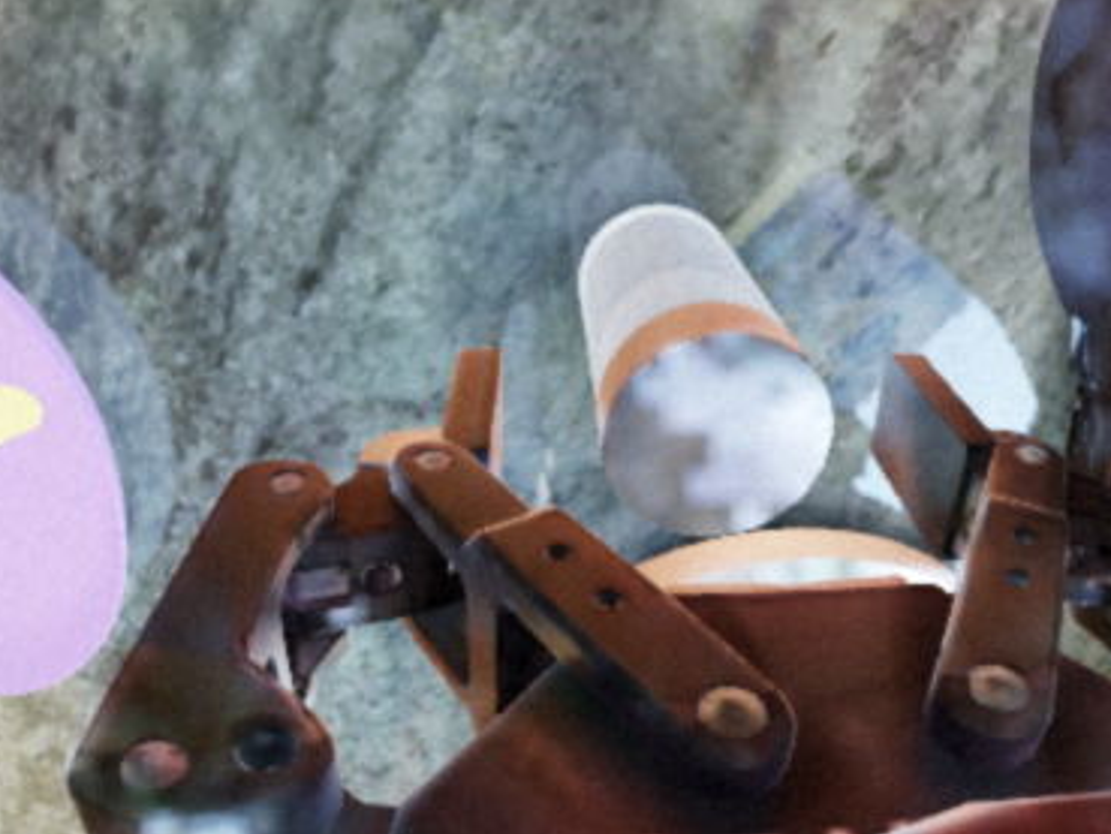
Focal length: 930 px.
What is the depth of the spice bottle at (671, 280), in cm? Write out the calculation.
Actual span ≈ 3.8 cm
Endpoints: (581, 314), (737, 256)
Span in pixels = √((737 - 581)² + (314 - 256)²) = 166 px
Depth = focal length · actual span / span in pixels = 930 · 3.8 / 166 = 21.3 cm
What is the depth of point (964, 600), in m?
0.09
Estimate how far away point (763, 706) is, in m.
0.07
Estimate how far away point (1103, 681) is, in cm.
8.1
